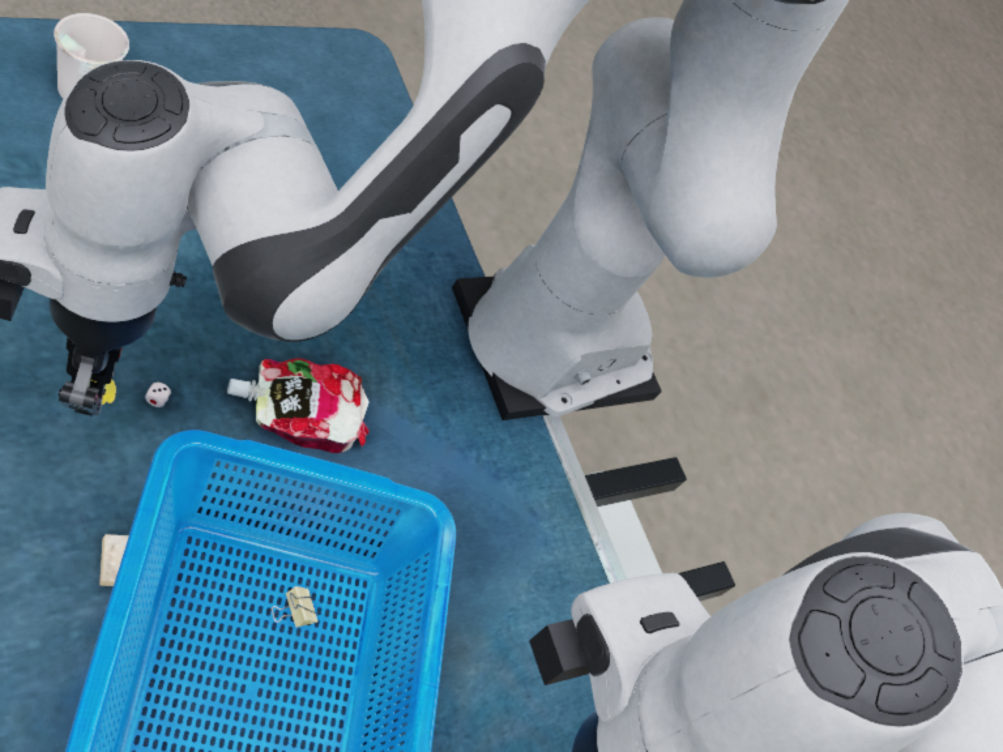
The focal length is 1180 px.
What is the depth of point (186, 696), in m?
0.97
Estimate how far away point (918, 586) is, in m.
0.48
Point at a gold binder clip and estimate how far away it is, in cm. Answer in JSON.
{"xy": [298, 601], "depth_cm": 104.0}
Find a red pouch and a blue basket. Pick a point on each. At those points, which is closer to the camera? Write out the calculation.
Red pouch: at (307, 398), depth ≈ 114.6 cm
Blue basket: at (132, 589), depth ≈ 90.1 cm
Depths: 90.1 < 114.6
Closer to the camera: blue basket
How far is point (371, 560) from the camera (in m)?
1.09
